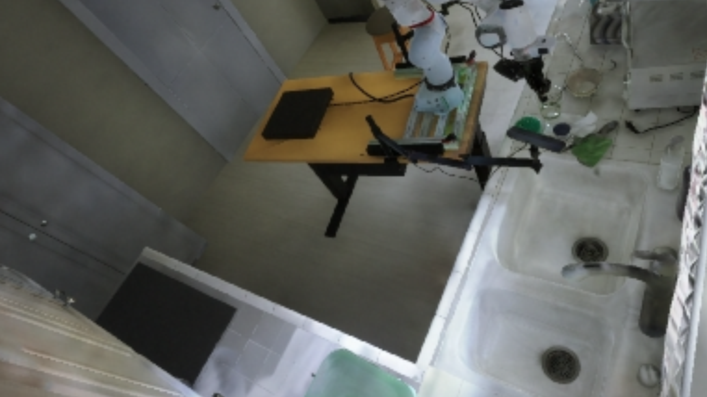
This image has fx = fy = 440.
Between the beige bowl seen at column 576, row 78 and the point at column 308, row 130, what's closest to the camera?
the beige bowl seen at column 576, row 78

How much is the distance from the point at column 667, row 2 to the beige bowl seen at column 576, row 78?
37 cm

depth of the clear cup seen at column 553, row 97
143 cm

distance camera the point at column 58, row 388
61 cm

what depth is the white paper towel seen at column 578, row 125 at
151 cm

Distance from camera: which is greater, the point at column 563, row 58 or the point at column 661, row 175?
the point at column 563, row 58

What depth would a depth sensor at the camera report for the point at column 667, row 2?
143 cm

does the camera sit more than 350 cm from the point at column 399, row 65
no

